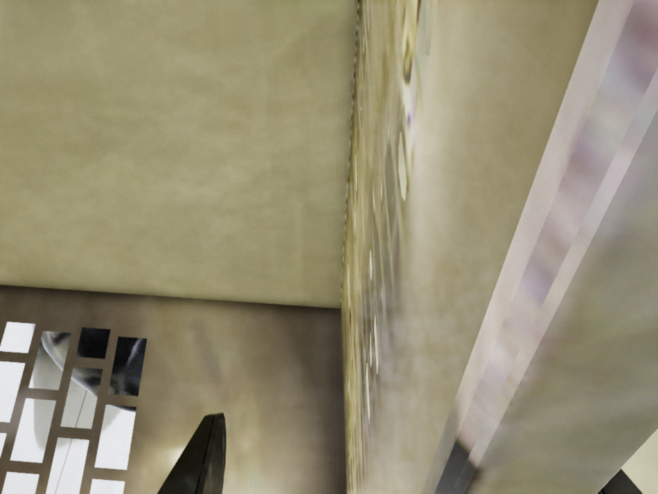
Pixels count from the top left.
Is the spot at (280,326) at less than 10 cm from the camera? No.
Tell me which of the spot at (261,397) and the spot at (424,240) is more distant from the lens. The spot at (261,397) is more distant.
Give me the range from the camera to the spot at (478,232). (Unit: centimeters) It's about 6.6 cm away.
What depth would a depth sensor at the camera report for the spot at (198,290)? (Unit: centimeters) 32.4 cm, roughly.
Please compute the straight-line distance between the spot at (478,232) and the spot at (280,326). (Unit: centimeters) The distance is about 26.4 cm.
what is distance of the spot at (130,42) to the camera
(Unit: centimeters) Maybe 21.4 cm.
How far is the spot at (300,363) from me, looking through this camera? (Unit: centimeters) Roughly 31.7 cm from the viewpoint.
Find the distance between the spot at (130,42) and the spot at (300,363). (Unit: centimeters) 15.2 cm or so.
